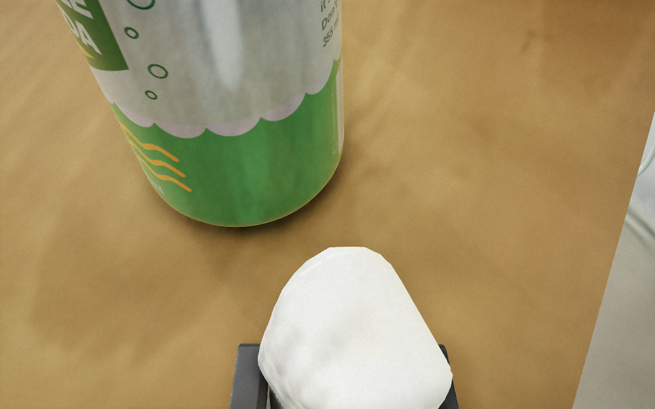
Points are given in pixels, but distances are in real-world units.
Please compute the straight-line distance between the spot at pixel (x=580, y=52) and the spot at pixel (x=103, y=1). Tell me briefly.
Roughly 17.2 centimeters in a straight line.

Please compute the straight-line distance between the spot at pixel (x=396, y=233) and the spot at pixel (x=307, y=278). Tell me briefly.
Roughly 8.0 centimeters in a straight line.

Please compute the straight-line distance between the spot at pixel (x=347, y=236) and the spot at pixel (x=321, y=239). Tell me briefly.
Roughly 0.8 centimeters in a straight line.

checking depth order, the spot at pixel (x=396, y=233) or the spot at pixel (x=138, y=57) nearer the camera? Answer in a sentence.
It's the spot at pixel (x=138, y=57).

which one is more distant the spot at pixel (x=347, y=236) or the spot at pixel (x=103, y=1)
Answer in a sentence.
It's the spot at pixel (x=347, y=236).

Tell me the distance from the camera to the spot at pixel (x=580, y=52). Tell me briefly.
Roughly 21.7 centimeters.

